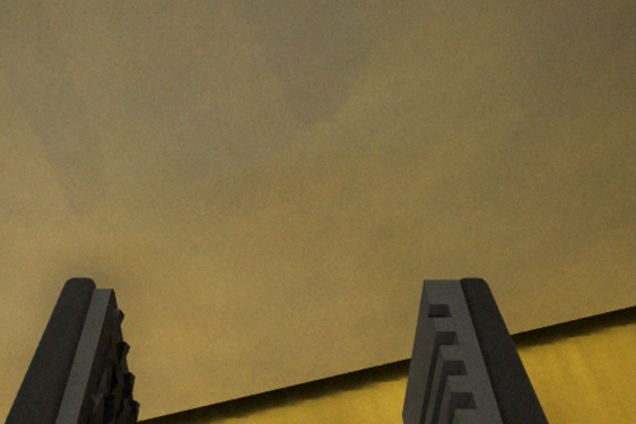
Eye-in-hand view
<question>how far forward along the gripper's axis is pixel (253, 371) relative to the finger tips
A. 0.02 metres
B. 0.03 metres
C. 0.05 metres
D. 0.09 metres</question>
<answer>B. 0.03 metres</answer>
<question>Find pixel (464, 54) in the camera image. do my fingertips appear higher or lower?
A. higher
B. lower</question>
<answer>B. lower</answer>
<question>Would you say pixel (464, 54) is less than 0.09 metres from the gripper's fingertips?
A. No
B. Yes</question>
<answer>B. Yes</answer>
